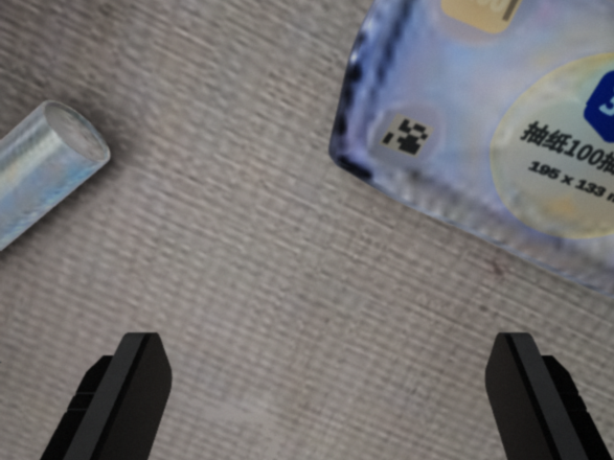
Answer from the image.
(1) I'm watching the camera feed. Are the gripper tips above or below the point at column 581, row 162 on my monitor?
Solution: The gripper tips appear below the point at column 581, row 162 in the image.
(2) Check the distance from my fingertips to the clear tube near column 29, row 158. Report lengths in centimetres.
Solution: Around 20.8 cm, I'd say.
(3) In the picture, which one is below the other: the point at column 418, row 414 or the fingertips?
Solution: The point at column 418, row 414 appears below the fingertips in the picture.
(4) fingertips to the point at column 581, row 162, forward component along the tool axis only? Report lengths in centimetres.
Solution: About 9.9 cm.
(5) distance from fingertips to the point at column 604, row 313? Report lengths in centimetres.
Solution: About 26.7 cm from the point at column 604, row 313.
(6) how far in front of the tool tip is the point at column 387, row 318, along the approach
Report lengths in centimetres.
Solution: 13.6 cm ahead.
